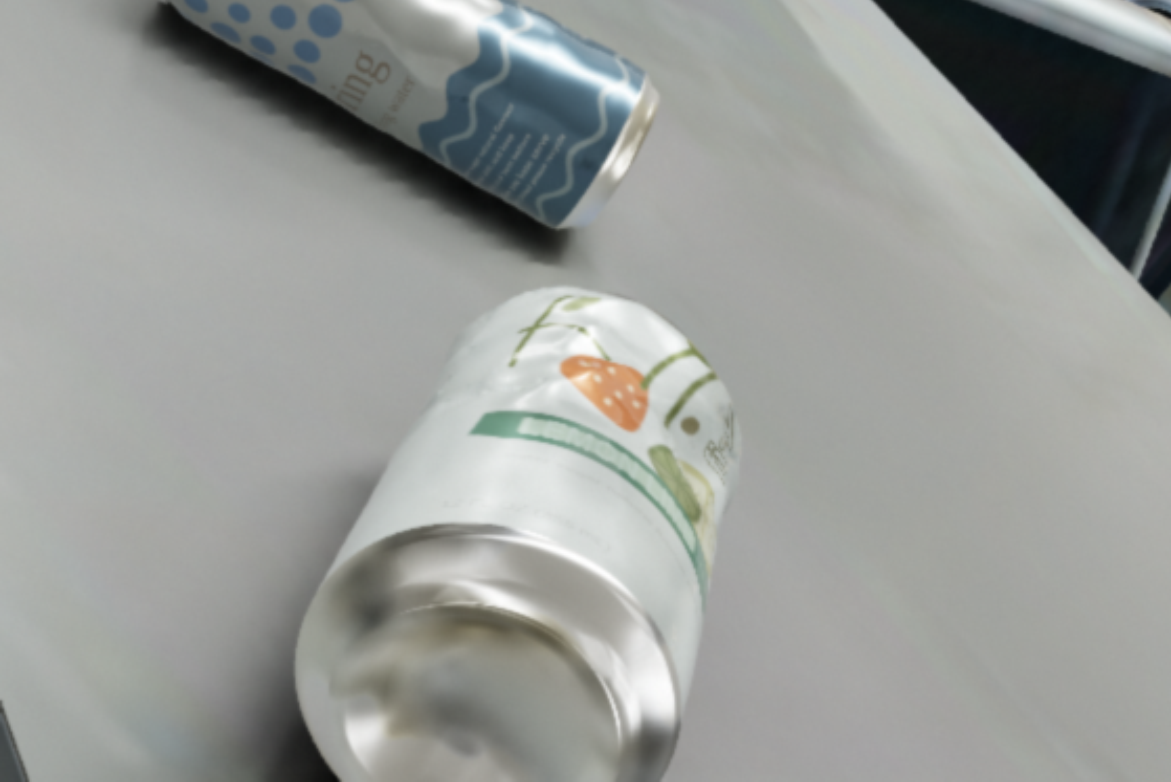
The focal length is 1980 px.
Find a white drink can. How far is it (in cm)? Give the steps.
Pixel: (621, 449)
Edges: (362, 509), (707, 591)
Apparent size = √((707 − 362)² + (591 − 509)²) = 355 px
True size ≈ 6.3 cm
Depth = focal length × true size / apparent size = 1980 × 6.3 / 355 = 35.1 cm
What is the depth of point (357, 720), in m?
0.330
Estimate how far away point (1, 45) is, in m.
0.484
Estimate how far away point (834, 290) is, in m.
0.664
